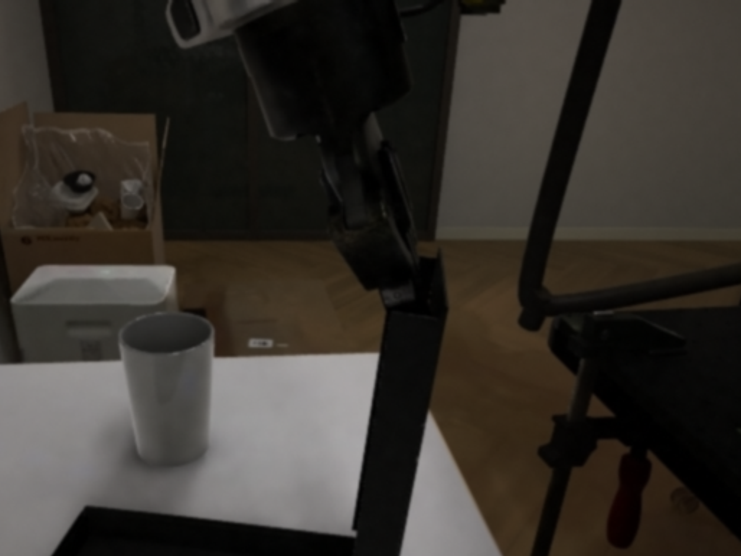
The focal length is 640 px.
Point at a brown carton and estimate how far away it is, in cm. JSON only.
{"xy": [90, 190], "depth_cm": 204.1}
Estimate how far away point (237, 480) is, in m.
0.60
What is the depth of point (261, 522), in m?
0.55
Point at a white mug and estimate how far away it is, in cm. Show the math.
Location: (182, 435)
Edges: (166, 312), (166, 466)
Size in pixels = 466 − 312 = 154 px
Actual size ≈ 14.5 cm
Depth = focal length × actual size ÷ size in pixels = 640 × 14.5 ÷ 154 = 60.3 cm
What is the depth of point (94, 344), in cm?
149.3
